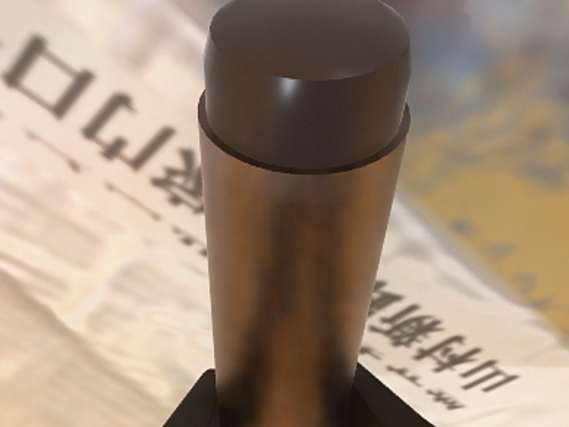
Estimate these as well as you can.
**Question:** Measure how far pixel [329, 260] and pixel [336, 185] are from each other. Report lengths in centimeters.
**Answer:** 1.1 centimetres

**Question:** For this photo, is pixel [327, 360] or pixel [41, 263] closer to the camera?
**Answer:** Pixel [327, 360]

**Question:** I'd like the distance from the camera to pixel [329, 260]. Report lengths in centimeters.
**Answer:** 6.9 centimetres

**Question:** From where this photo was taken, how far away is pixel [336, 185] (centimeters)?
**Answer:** 6.2 centimetres

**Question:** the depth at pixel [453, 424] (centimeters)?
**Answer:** 15.5 centimetres

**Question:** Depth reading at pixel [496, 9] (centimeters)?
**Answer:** 8.3 centimetres

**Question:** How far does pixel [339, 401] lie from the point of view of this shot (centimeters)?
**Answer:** 9.5 centimetres

